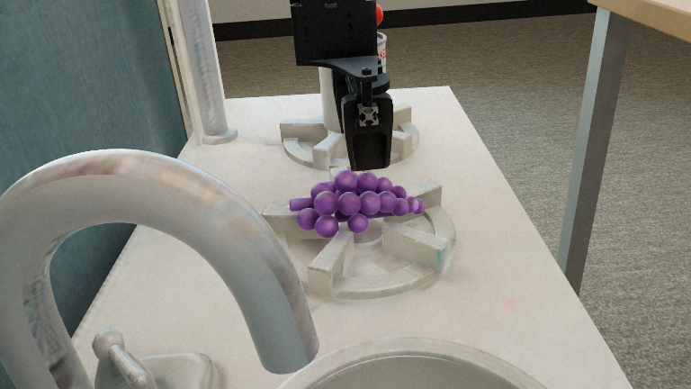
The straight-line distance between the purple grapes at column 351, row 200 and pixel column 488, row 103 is 1732 millimeters.
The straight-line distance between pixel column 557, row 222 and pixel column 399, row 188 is 1015 millimeters.
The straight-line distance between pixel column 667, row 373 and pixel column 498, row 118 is 1110 millimeters.
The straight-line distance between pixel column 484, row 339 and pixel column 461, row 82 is 2003 millimeters.
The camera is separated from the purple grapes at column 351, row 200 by 333 millimeters.
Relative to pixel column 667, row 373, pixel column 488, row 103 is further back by 1089 millimeters.
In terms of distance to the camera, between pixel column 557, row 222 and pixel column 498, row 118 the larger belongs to pixel column 498, row 118.
